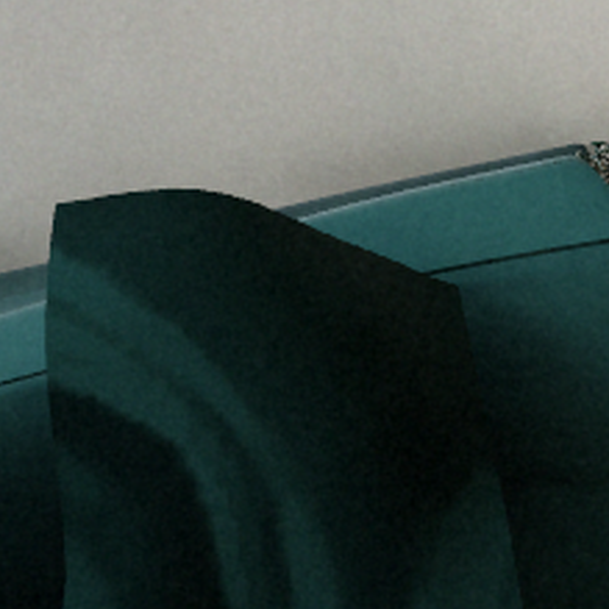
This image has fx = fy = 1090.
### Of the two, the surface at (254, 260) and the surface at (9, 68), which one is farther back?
The surface at (9, 68)

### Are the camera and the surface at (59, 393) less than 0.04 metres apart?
No

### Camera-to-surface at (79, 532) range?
Approx. 0.07 metres

